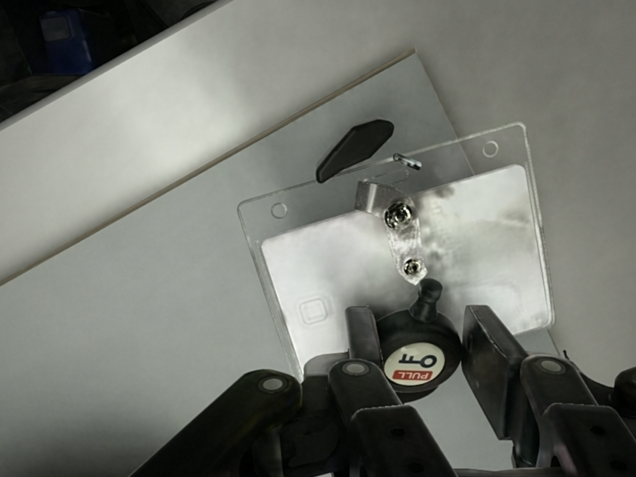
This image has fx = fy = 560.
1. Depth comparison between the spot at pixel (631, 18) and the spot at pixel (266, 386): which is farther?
spot at pixel (631, 18)
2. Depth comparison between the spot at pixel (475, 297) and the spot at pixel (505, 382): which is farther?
spot at pixel (475, 297)
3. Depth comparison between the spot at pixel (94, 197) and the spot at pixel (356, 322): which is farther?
spot at pixel (94, 197)
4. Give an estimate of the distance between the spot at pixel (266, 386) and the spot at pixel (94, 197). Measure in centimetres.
13.3
